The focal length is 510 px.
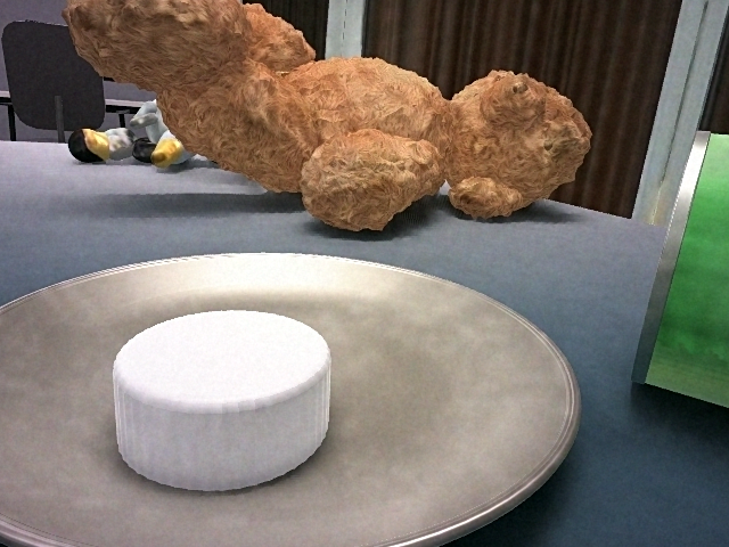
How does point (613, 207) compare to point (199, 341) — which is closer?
point (199, 341)

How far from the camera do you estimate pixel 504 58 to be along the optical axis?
61.9 cm

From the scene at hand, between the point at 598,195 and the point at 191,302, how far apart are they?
1.730ft

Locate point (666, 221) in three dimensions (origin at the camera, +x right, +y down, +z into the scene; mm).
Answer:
(308, -53, 508)

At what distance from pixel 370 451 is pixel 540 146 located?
0.970 feet

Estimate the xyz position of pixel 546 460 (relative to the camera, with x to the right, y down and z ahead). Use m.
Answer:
(0.029, 0.030, 0.080)

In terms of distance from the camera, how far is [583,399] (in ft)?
0.409

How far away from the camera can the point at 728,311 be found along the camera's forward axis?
0.098 meters

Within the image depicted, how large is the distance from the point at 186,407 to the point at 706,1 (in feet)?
1.874

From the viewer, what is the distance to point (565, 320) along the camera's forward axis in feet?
0.576

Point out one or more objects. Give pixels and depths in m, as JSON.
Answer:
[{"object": "brown teddy bear", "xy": [366, 124], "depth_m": 0.319}]

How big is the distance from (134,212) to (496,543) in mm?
268

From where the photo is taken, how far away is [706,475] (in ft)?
0.326

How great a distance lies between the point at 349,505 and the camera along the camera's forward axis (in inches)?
3.12

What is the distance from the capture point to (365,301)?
0.545 ft

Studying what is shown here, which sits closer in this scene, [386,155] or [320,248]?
[320,248]

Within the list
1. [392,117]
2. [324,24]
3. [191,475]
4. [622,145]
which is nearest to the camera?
[191,475]

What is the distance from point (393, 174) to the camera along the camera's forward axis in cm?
26.6
